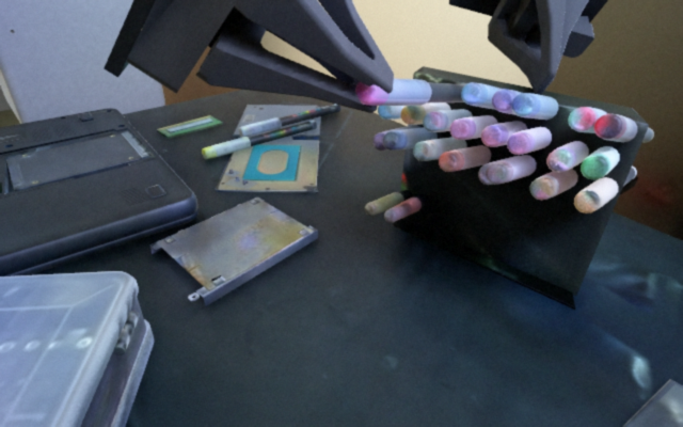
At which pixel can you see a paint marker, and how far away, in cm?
[398, 95], 20.6 cm

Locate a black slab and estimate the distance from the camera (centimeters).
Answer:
(33, 174), 38.2 centimeters

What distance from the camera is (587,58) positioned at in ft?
4.626

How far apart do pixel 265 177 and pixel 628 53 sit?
136.6 centimetres

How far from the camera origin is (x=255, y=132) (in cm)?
50.8

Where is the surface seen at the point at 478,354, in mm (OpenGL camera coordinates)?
(79, -82, -256)

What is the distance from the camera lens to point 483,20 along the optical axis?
5.443 ft

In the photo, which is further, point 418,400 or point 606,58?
point 606,58

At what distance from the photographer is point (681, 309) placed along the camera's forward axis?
29.1 centimetres

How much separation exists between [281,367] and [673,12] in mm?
1486

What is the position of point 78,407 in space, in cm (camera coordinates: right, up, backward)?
(-10.3, -7.6, -17.4)

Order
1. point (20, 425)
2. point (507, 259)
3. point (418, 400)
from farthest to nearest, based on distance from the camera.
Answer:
point (507, 259) > point (418, 400) > point (20, 425)

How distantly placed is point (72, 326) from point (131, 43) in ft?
0.431

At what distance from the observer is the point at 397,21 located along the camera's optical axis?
1973 millimetres

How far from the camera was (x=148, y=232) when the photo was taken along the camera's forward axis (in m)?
0.340

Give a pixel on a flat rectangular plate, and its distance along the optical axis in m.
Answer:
[266, 162], 0.450 m

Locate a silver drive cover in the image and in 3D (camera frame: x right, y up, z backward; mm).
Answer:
(237, 249), at (-75, -26, -319)

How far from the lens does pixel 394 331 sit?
0.270 m

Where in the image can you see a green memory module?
(180, 131)

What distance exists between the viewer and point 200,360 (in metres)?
0.249

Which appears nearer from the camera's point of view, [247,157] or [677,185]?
[247,157]

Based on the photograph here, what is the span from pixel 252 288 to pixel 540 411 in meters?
0.184
